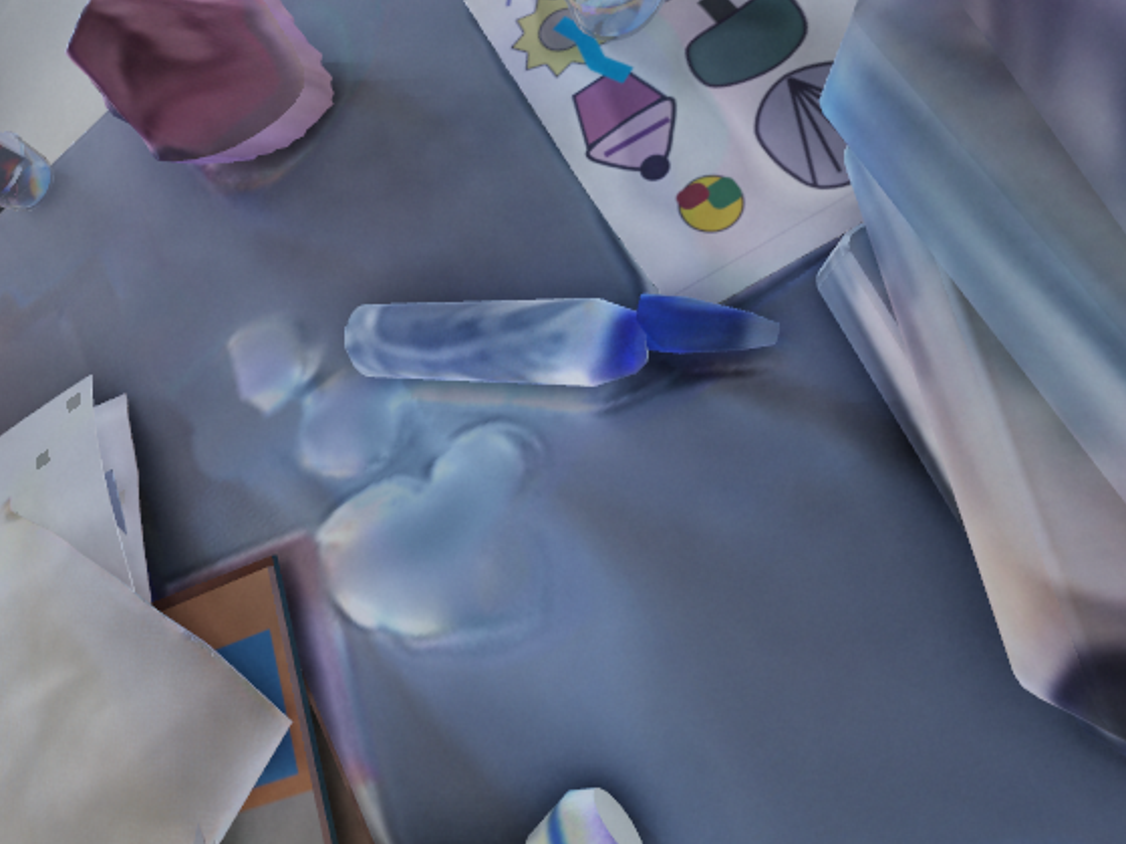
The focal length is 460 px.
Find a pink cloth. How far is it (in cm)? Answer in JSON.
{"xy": [186, 29], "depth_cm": 17.9}
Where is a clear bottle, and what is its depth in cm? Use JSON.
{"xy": [470, 331], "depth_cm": 14.4}
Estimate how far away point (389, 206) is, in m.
0.192
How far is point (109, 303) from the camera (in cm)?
22.7
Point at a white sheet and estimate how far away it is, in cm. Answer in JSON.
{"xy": [49, 496], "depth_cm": 19.1}
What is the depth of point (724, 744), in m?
0.135
